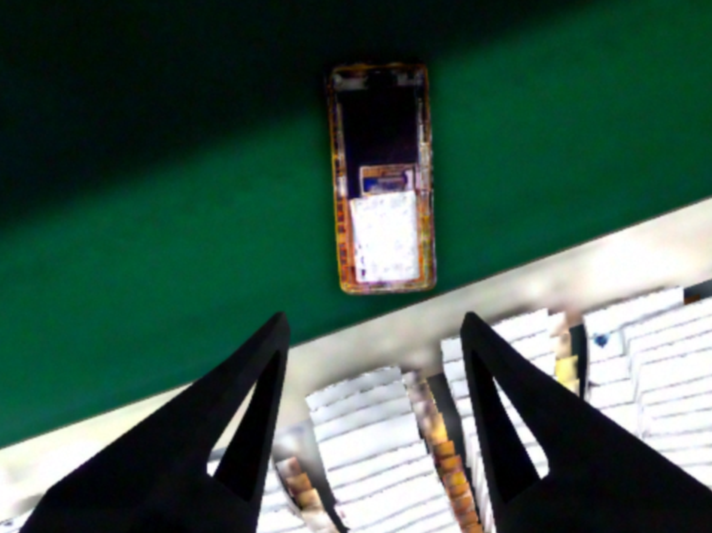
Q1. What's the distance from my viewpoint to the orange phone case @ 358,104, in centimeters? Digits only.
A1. 15

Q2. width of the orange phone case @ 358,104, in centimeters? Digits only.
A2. 5

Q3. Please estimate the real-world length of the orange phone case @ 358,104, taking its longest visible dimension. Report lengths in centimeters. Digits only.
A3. 12

